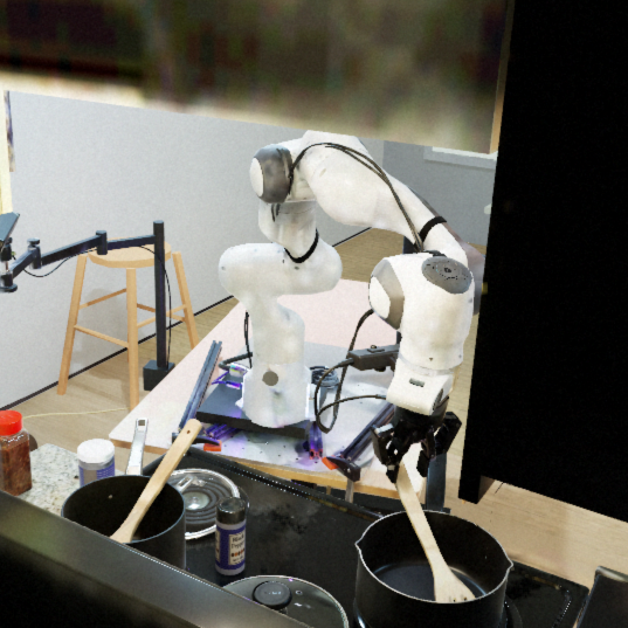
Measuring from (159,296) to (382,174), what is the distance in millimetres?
1022

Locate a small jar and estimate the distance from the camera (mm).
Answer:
[227, 563], 1333 mm

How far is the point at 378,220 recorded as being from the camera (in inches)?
55.54

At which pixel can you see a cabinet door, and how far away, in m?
(4,108), 1.154 m

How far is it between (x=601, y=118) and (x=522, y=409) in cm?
18.3

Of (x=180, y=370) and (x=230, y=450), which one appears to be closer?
(x=230, y=450)

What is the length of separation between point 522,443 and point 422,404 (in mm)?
621

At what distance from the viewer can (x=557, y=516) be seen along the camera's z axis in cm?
314.8

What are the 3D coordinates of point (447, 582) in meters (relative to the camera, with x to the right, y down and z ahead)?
(0.184, 0.372, 1.258)

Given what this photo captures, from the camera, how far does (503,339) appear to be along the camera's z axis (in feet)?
1.826

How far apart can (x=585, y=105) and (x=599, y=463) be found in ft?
0.699

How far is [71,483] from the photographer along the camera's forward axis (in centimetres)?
165.3

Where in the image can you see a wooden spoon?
(442, 586)

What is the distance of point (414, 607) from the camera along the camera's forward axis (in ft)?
3.806

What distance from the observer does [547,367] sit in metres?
0.548

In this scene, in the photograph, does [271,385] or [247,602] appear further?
[271,385]

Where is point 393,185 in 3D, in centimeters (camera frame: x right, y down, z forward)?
(12.3, -19.9, 139.2)

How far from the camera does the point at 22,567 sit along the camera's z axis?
0.931 metres

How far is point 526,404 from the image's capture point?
22.12 inches

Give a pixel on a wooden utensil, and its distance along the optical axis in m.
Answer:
[142, 508], 1.312 m

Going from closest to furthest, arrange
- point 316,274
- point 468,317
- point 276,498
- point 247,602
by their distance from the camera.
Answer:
1. point 247,602
2. point 468,317
3. point 276,498
4. point 316,274
